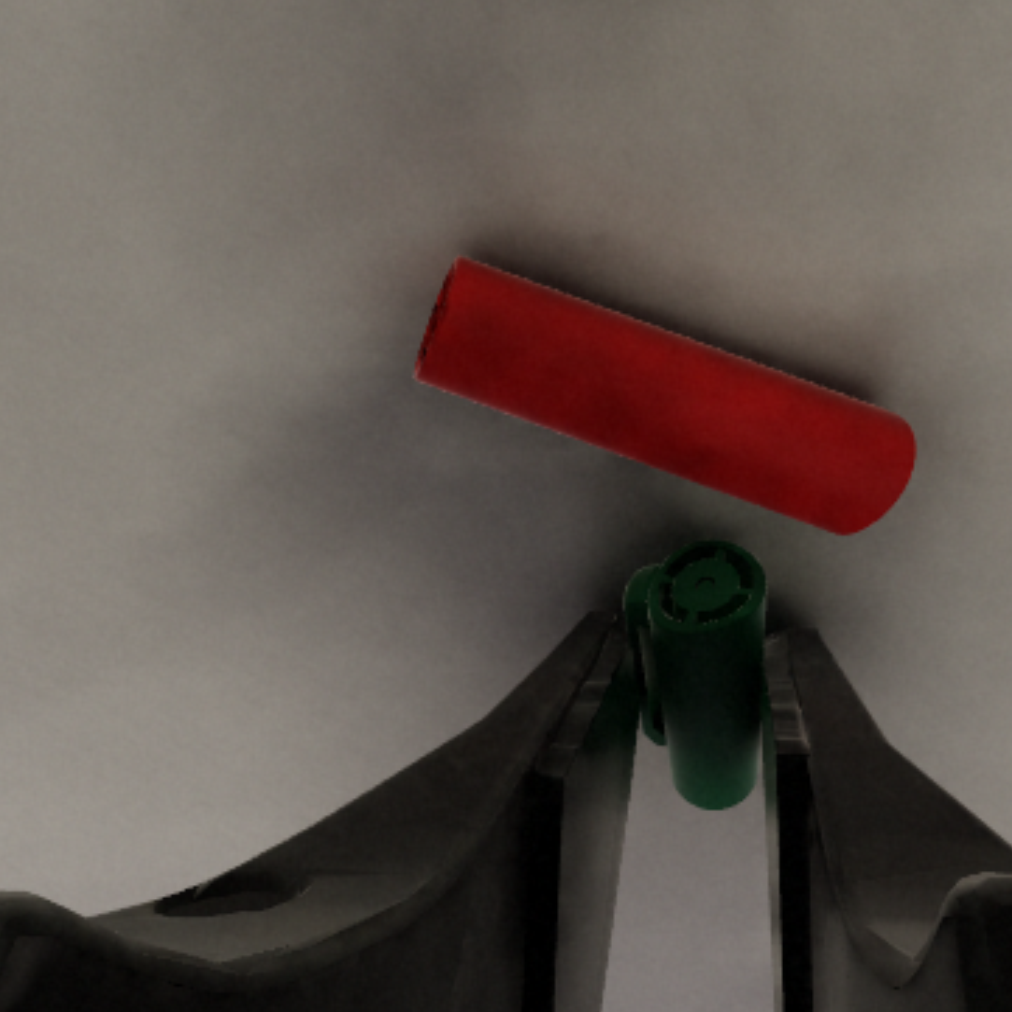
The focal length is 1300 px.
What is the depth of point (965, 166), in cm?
9.9
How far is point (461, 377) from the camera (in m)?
0.10
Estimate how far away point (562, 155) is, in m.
0.10
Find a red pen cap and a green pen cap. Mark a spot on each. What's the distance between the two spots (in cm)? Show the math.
Red pen cap: at (477, 334), depth ≈ 10.1 cm
Green pen cap: at (691, 629), depth ≈ 12.7 cm
Gap across the image ≈ 3.2 cm
Depth gap = 12.7 − 10.1 = 2.6 cm
Distance = √(gap across the image² + depth gap²) = √(3.2² + 2.6²) = 4.1 cm
